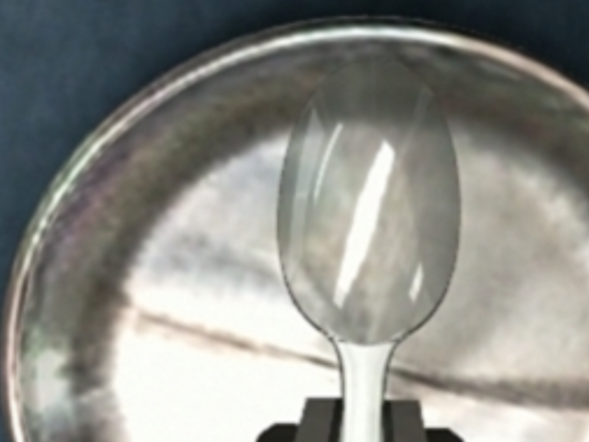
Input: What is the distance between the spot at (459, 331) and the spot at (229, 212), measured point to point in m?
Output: About 0.051 m apart.
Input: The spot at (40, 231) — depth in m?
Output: I'd say 0.165 m.
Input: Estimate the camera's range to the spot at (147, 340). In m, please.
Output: 0.182 m from the camera.
